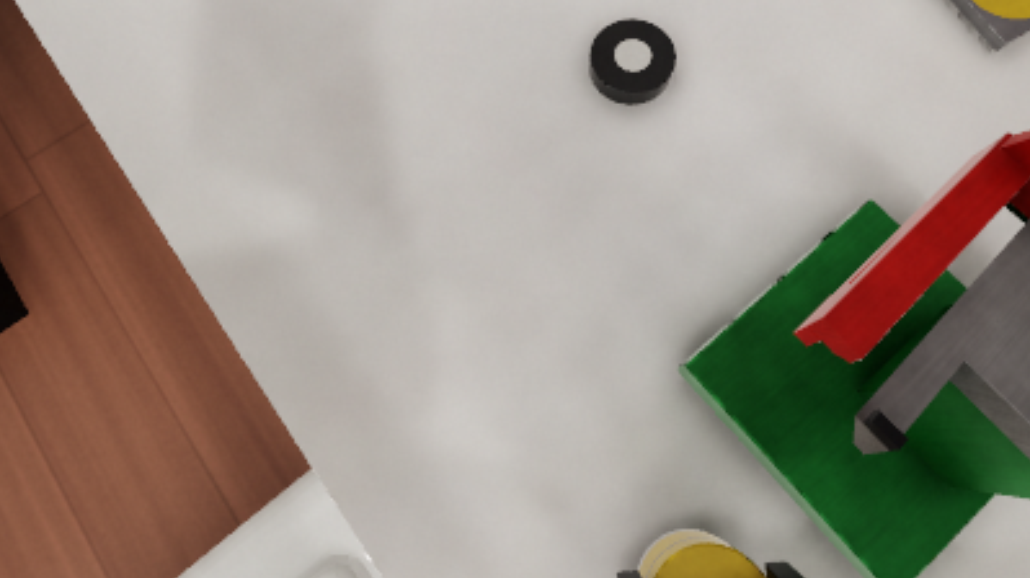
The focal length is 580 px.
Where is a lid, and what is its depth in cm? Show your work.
Location: (615, 60)
Opposite edges: (591, 51), (673, 72)
Apparent size = √((673 - 591)² + (72 - 51)²) = 85 px
Actual size ≈ 3.6 cm
Distance from the camera = focal length × actual size / apparent size = 580 × 3.6 / 85 = 24.6 cm
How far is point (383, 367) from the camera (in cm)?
23.0
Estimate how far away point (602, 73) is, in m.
0.250
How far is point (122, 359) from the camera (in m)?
0.978
